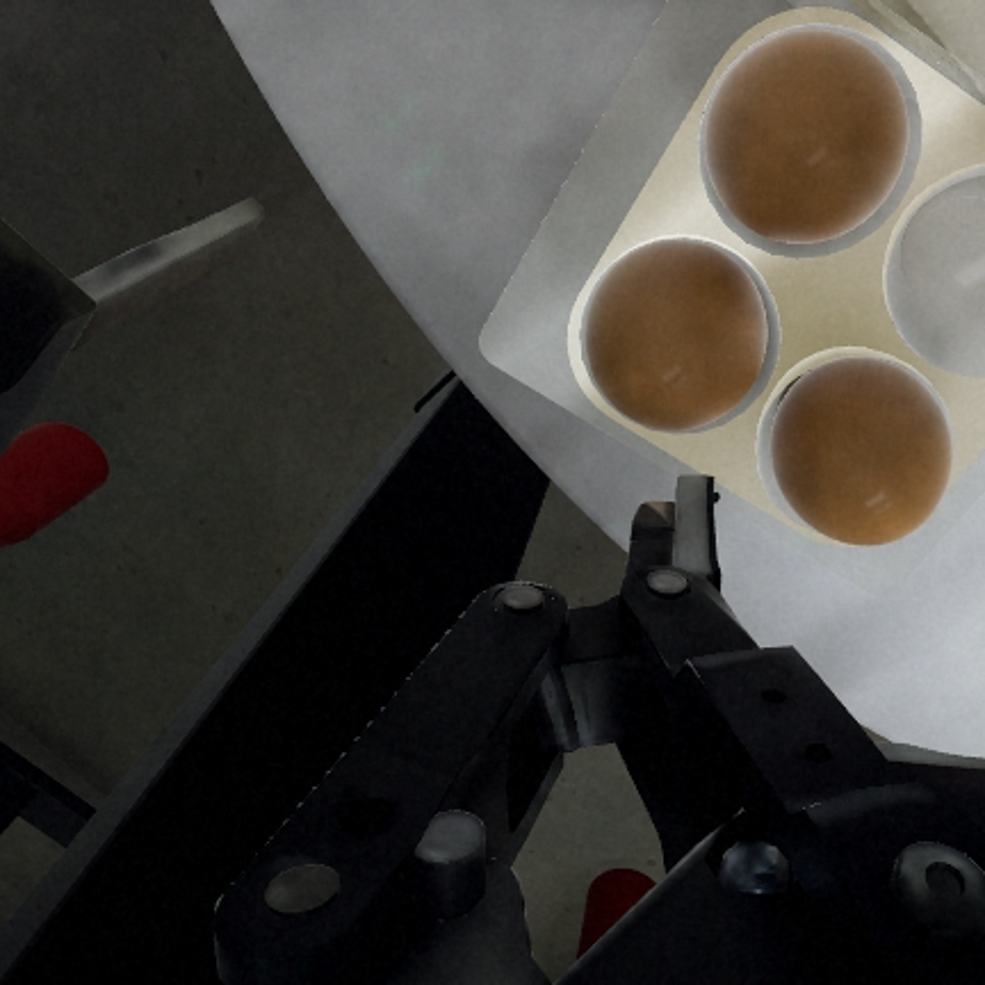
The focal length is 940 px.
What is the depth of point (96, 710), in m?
1.226
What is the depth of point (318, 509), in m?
1.076
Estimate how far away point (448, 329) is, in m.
0.255
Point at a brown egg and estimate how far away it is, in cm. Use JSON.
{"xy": [858, 432], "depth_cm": 20.1}
